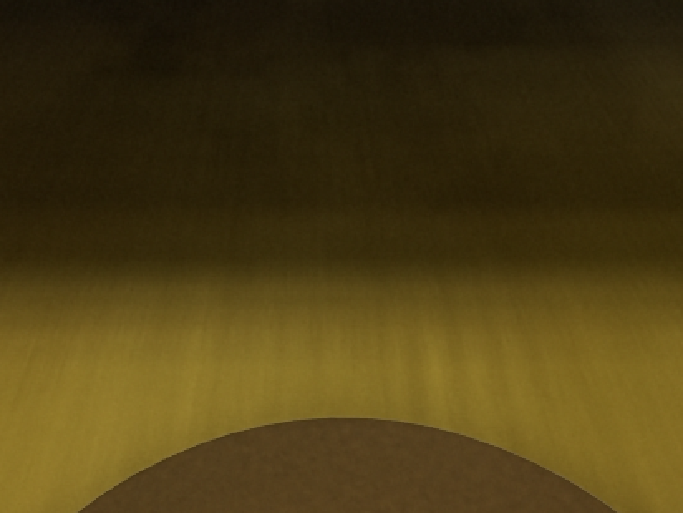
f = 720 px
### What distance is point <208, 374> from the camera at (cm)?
About 11.6 cm.

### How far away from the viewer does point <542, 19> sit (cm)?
About 22.3 cm.

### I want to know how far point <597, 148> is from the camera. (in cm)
About 16.8 cm.

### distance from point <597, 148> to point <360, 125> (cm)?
About 5.5 cm.

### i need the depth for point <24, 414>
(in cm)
About 11.0 cm.

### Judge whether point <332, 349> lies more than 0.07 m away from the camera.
Yes.

